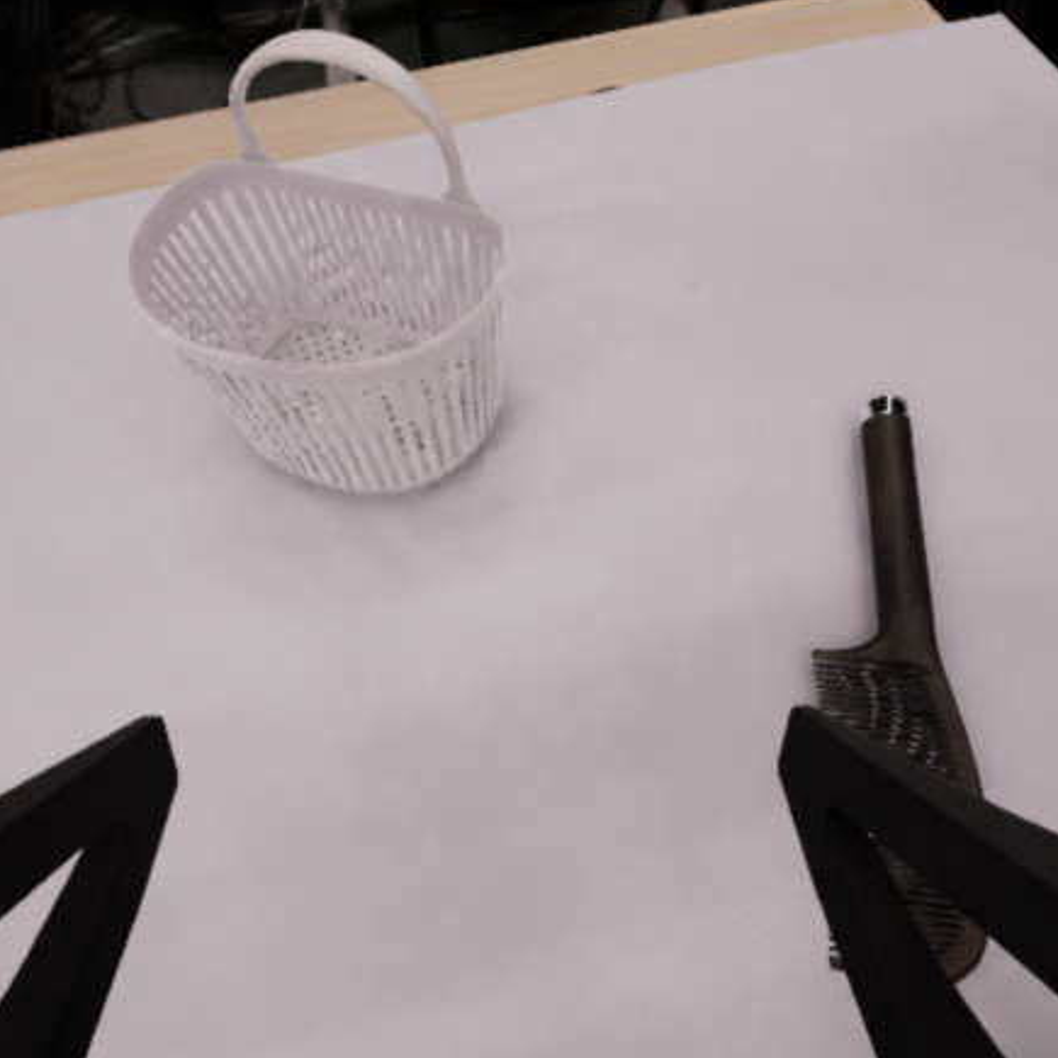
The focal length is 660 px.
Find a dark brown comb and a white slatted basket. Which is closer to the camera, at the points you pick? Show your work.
Dark brown comb: pixel (898, 626), depth ≈ 24.8 cm
White slatted basket: pixel (263, 378), depth ≈ 22.3 cm
Compare the depths: 22.3 < 24.8
Closer: white slatted basket
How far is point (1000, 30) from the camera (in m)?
0.417
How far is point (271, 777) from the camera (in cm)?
25.2
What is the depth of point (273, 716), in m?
0.261
